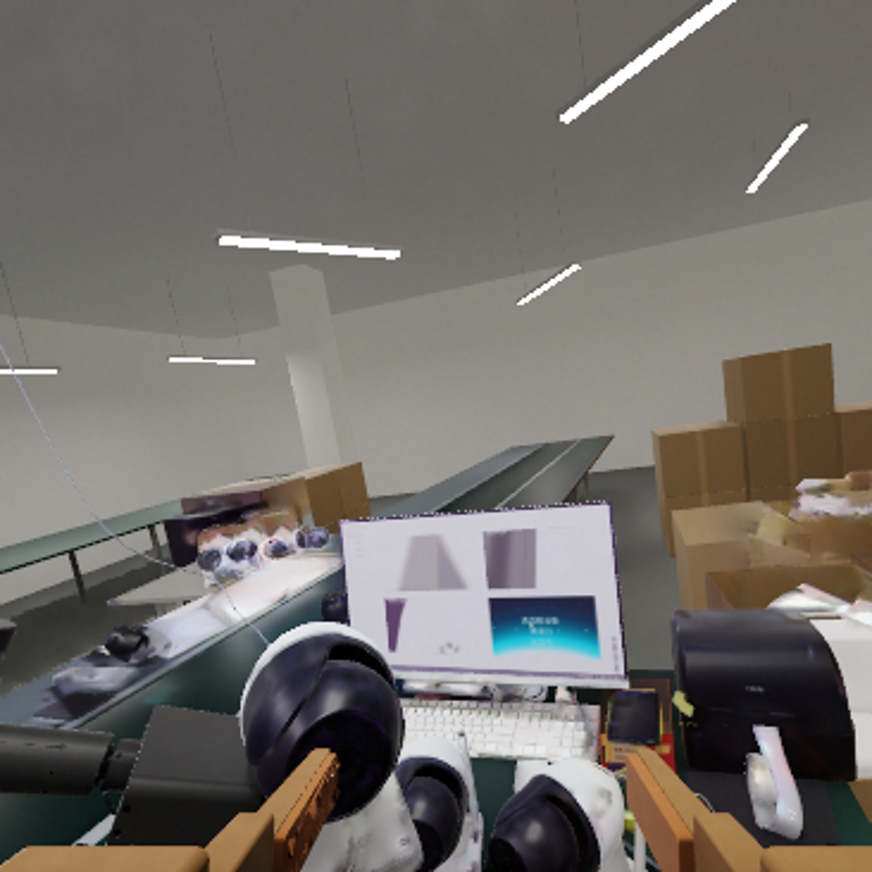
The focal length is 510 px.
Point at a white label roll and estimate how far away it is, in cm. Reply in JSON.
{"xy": [770, 804], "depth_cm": 72.6}
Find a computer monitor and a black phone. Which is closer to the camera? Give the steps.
Computer monitor: pixel (491, 575), depth ~ 94.2 cm
Black phone: pixel (627, 723), depth ~ 83.5 cm
Compare the depths: 83.5 < 94.2
Closer to the camera: black phone
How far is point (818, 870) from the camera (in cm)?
6.7
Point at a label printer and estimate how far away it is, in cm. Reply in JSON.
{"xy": [751, 665], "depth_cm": 76.9}
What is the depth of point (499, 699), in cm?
107.4
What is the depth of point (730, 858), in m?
0.082
